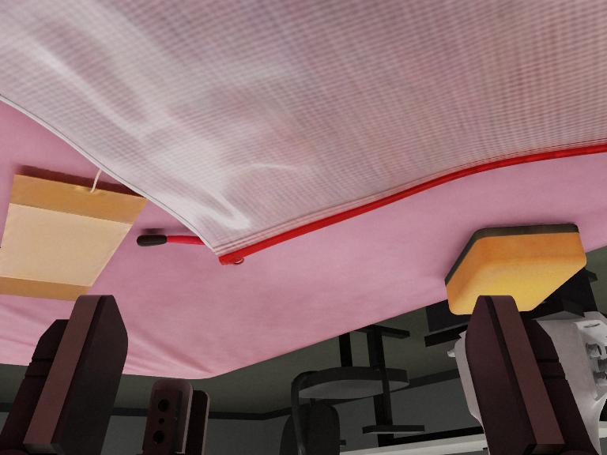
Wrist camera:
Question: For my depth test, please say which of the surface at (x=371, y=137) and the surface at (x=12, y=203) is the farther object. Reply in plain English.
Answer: Farther: the surface at (x=12, y=203)

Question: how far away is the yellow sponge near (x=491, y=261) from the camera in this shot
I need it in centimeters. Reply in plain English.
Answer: Looks like 37.4 centimetres.

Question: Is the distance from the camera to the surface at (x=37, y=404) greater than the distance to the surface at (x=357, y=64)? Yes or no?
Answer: no

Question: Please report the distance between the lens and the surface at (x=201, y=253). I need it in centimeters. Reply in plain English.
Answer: 40.0 centimetres.

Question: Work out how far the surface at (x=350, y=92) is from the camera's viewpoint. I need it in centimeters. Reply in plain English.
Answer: Roughly 23.0 centimetres.

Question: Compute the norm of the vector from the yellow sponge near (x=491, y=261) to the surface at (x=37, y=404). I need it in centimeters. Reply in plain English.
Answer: Straight line: 32.0 centimetres.

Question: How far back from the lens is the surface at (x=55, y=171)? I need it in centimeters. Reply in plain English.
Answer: Close to 29.2 centimetres.

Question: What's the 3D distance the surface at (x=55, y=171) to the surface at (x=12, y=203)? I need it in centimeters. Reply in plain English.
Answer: They're about 4.3 centimetres apart.

